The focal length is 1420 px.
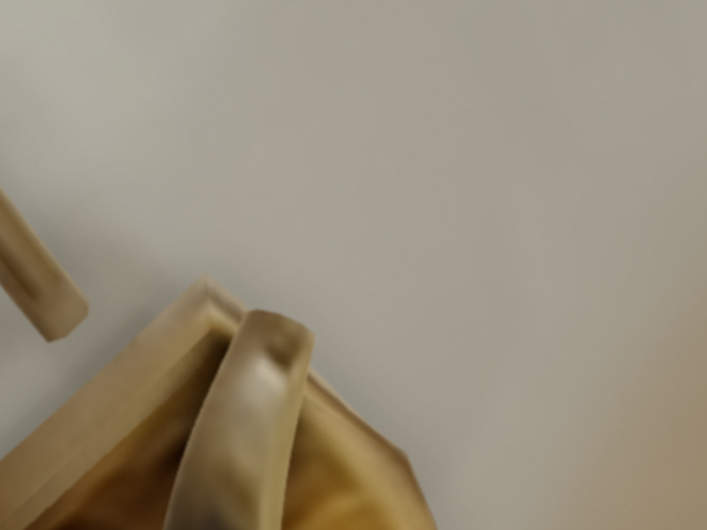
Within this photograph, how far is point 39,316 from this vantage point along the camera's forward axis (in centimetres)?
10.3

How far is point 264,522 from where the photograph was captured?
0.295 feet

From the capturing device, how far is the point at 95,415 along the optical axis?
0.106 meters

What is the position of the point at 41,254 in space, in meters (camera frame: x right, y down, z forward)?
(-0.023, -0.001, 0.102)

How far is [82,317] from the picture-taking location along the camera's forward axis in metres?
0.104

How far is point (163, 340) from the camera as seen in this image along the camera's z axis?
0.106 meters

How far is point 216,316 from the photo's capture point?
0.340 feet

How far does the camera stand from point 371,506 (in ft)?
0.363

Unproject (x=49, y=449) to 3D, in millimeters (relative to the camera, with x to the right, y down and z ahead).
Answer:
(-23, 14, 108)

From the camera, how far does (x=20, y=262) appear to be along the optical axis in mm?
101

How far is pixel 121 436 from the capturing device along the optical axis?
104 mm

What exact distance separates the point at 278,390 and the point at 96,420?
0.065ft

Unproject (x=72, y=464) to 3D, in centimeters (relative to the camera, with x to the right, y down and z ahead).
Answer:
(-2.1, 1.5, 10.5)
